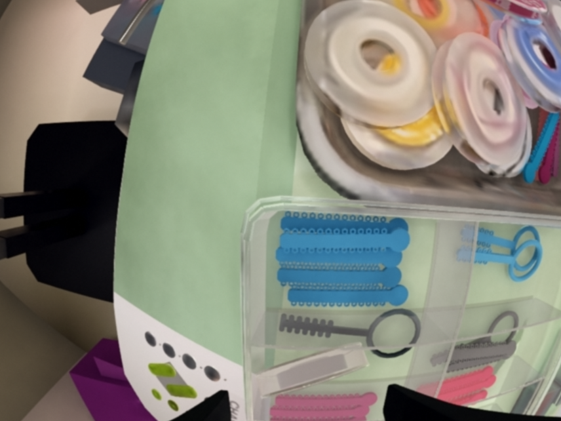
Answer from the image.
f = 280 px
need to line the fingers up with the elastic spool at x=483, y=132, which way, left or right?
In this image, the elastic spool at x=483, y=132 sits on the gripper's right.
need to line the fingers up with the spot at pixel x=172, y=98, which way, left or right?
In this image, the spot at pixel x=172, y=98 sits on the gripper's left.
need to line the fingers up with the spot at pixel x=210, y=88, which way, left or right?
In this image, the spot at pixel x=210, y=88 sits on the gripper's left.
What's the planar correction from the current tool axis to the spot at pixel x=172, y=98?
To line the gripper up with the spot at pixel x=172, y=98 in its own frame, it should move 7.6 cm to the left and 13.5 cm up.
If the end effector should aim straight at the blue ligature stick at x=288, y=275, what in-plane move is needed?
For a straight-on approach to the blue ligature stick at x=288, y=275, shift the end effector 0.7 cm to the left and 3.9 cm up.
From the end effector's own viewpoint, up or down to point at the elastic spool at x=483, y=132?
In the wrist camera frame, the gripper points at the elastic spool at x=483, y=132 by going up.
